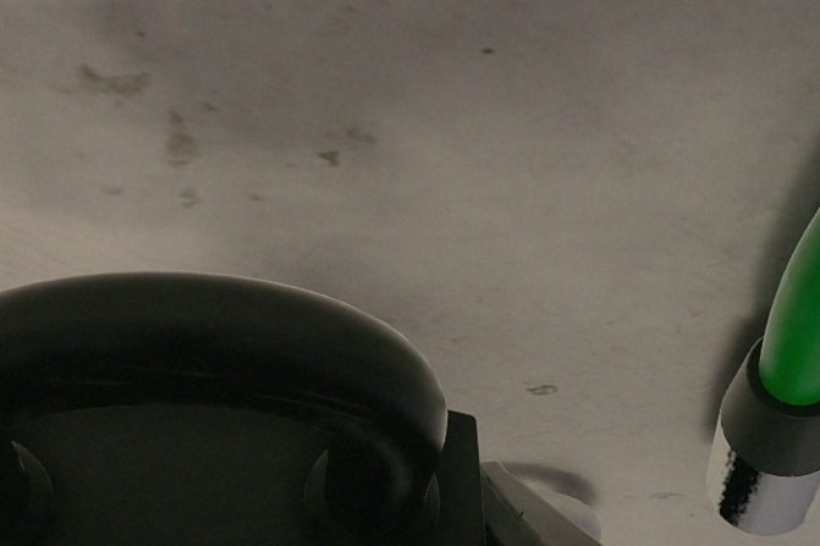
In camera coordinates, the green cable lock near (790, 478) has a depth of 25.5 centimetres.
